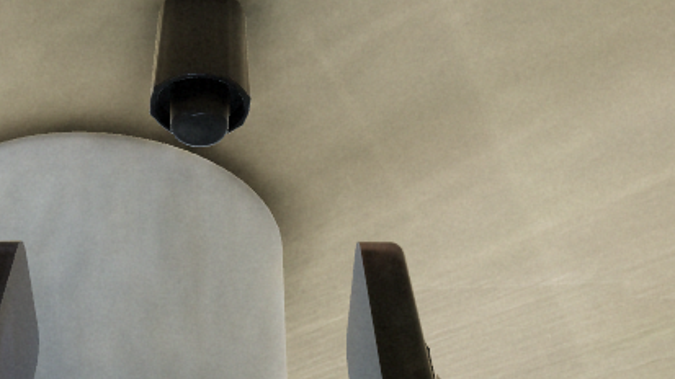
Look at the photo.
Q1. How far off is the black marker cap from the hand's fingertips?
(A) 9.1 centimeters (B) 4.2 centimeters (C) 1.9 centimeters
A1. B

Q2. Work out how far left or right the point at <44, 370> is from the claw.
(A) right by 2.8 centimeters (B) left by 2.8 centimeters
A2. B

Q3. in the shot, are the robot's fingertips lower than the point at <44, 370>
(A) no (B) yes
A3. A

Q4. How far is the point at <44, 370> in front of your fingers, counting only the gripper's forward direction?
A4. 1.3 centimeters

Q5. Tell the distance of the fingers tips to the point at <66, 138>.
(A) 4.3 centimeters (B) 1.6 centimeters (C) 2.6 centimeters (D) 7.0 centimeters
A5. D

